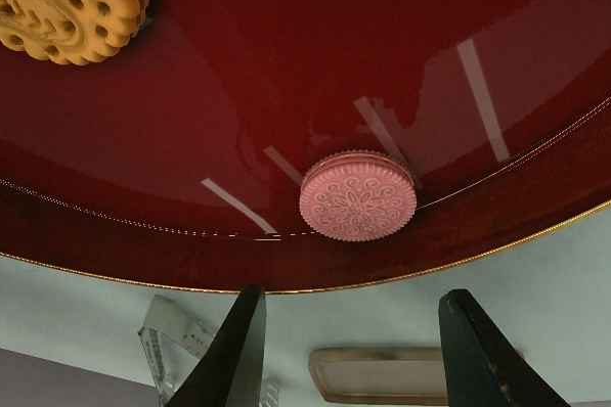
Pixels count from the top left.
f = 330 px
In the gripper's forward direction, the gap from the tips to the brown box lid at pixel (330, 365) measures 5.8 inches.
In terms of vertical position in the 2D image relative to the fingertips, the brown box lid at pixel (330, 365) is further down.
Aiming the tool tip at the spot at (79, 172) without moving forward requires 4.1 inches left and 1.3 inches up.
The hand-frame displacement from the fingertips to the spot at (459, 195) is 1.7 inches right, 0.9 inches up and 1.6 inches forward.
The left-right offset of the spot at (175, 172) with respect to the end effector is 2.6 inches left.
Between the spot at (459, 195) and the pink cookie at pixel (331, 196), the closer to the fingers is the pink cookie at pixel (331, 196).
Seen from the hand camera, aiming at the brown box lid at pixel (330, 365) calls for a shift down.
